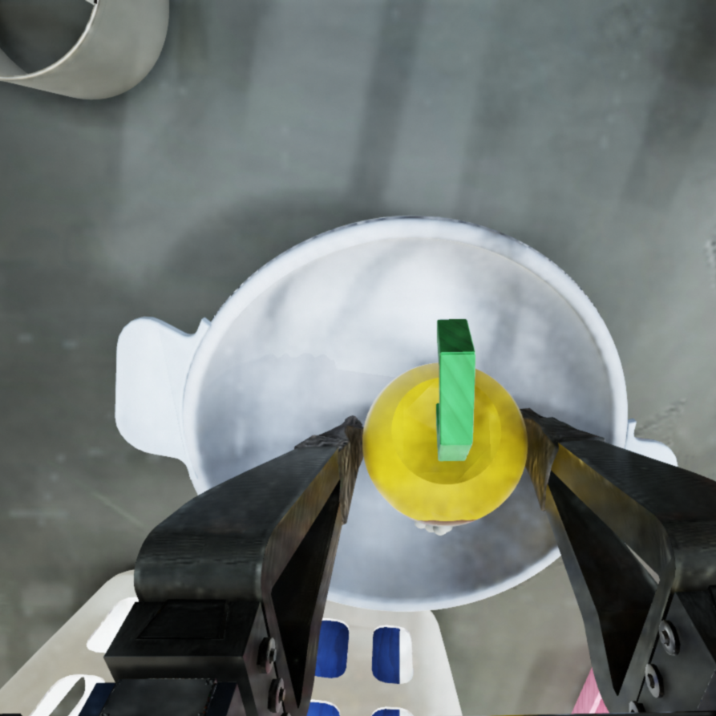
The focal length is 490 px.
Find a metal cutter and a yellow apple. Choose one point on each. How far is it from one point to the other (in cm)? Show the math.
Metal cutter: at (111, 69), depth ≈ 12.7 cm
Yellow apple: at (427, 442), depth ≈ 12.7 cm
Gap across the image ≈ 12.8 cm
Depth gap = 12.7 − 12.7 = 0.0 cm
Total distance = √(gap across the image² + depth gap²) = √(12.8² + 0.0²) = 12.8 cm
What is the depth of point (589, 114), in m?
0.150
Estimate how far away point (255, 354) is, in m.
0.152
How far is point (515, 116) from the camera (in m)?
0.150
